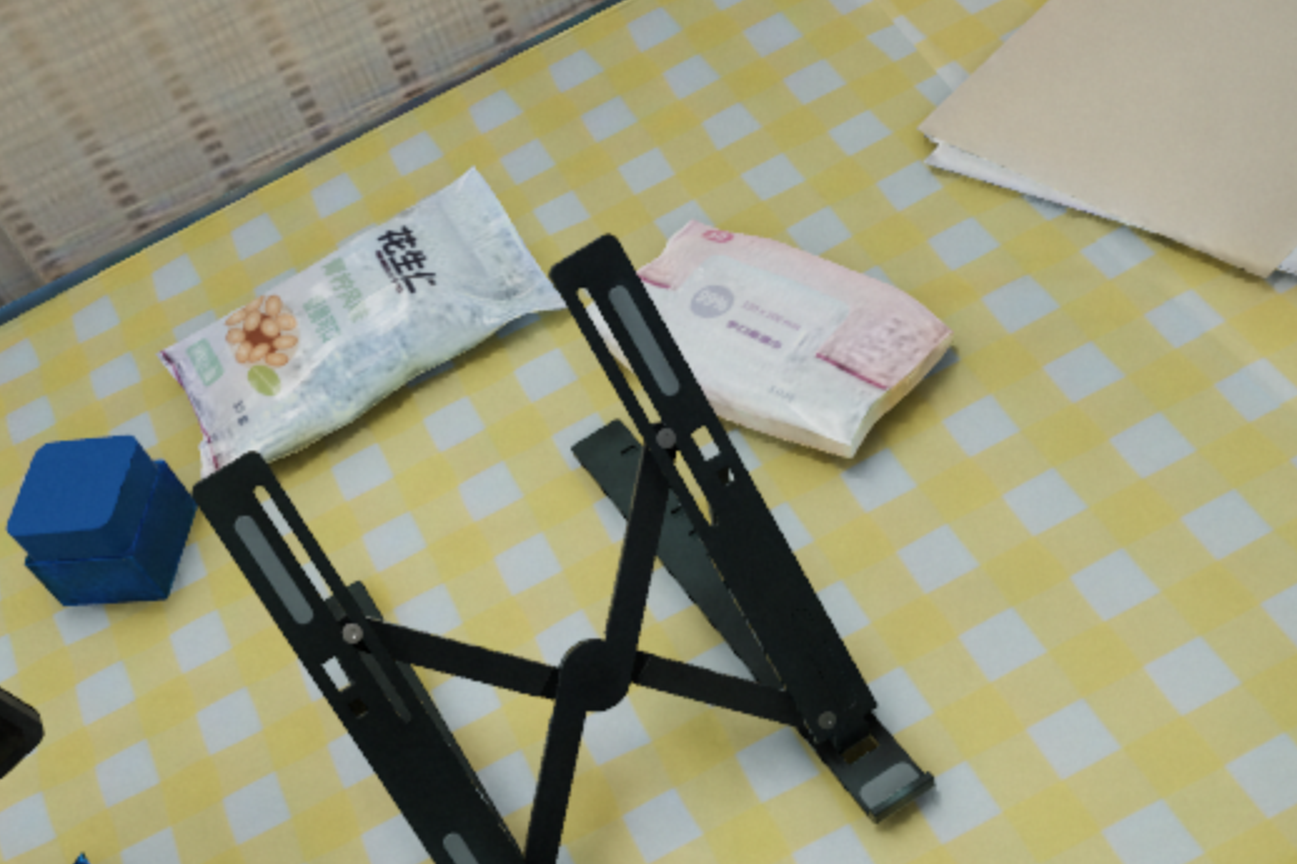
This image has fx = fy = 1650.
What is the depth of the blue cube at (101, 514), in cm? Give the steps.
Physical span ≈ 9.4 cm
Edges: (73, 605), (127, 435)
Apparent span = √((127 − 73)² + (605 − 435)²) = 178 px
Distance from the camera = focal length × physical span / apparent span = 1650 × 9.4 / 178 = 87.1 cm
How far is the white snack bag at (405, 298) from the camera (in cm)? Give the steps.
Physical span ≈ 19.6 cm
Edges: (195, 411), (520, 237)
Apparent span = √((520 − 195)² + (411 − 237)²) = 369 px
Distance from the camera = focal length × physical span / apparent span = 1650 × 19.6 / 369 = 87.6 cm
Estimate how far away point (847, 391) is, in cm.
76.0
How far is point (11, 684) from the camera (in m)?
0.837
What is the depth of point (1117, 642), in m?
0.682
